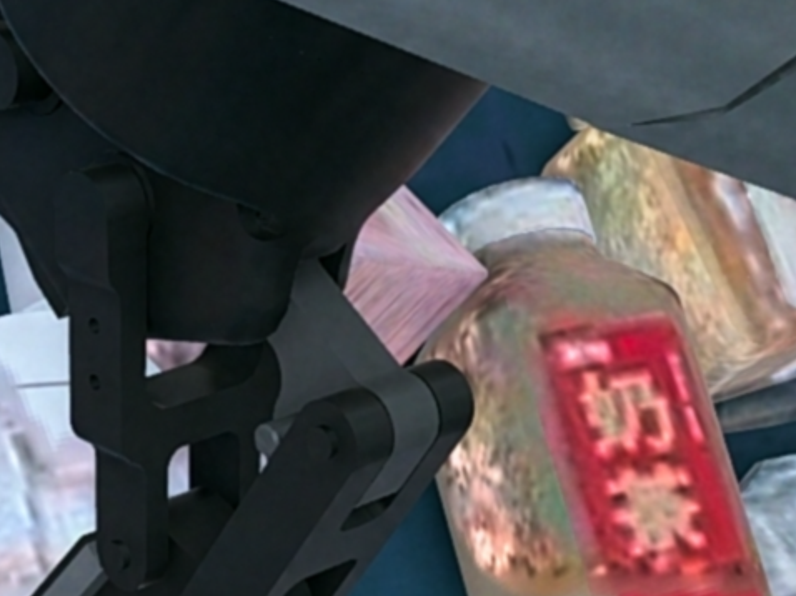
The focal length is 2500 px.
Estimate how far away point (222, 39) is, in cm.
31.4
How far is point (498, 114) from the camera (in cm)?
69.8
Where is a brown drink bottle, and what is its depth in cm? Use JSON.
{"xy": [550, 561], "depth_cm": 58.3}
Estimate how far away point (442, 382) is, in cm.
35.4
